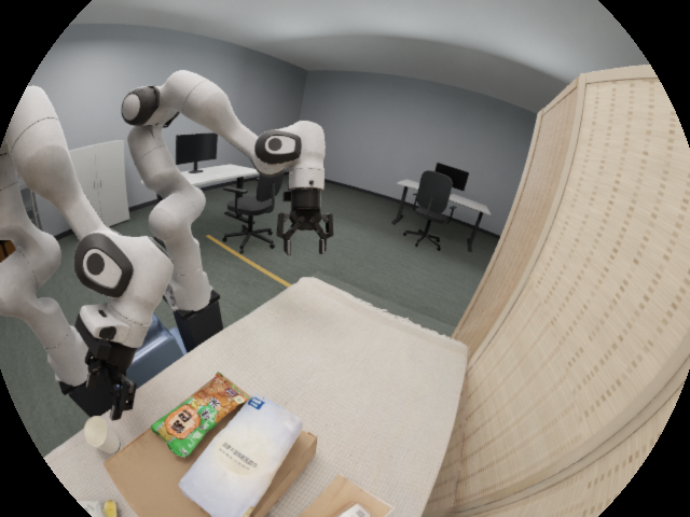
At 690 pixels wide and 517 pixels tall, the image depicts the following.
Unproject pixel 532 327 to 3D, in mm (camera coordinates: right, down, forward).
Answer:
(463, 172, 480)

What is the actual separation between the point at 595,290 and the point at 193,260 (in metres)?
1.019

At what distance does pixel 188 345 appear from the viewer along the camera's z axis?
0.826m

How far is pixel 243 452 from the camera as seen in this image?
242 mm

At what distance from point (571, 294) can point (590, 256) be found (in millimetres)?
90

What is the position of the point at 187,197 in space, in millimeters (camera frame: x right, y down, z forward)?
(-452, -174, 601)

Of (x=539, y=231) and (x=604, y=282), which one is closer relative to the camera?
(x=604, y=282)

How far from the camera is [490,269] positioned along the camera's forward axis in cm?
104.3

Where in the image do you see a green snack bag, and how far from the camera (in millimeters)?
[178, 430], 292 millimeters

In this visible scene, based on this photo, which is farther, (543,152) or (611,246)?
(543,152)

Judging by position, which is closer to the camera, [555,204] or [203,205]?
[555,204]

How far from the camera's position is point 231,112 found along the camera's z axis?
1.725ft

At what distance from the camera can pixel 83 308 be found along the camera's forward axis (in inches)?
8.89

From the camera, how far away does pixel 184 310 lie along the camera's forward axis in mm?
711

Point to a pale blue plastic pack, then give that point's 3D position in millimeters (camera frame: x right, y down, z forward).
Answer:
(244, 470), at (-131, 276, 223)

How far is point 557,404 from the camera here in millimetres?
307

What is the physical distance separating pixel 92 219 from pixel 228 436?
0.447m

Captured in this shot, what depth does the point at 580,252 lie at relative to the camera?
0.361m

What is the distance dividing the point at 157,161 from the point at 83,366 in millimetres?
615
